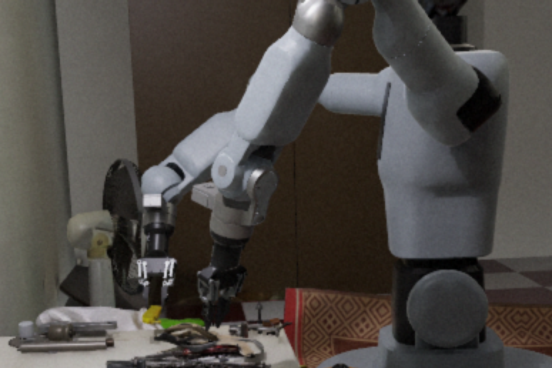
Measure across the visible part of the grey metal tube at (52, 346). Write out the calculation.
Real span ≈ 18.8 cm
Endpoints: (20, 348), (106, 345)
Span in the image = sqrt((106 - 20)^2 + (348 - 345)^2) = 86 px
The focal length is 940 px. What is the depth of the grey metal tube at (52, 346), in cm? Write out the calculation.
Depth = focal length * real span / span in the image = 940 * 18.8 / 86 = 205.5 cm
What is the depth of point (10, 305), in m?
2.810
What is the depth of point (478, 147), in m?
1.666
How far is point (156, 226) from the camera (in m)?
2.129
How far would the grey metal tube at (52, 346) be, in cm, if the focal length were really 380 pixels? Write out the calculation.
Depth = focal length * real span / span in the image = 380 * 18.8 / 86 = 83.1 cm
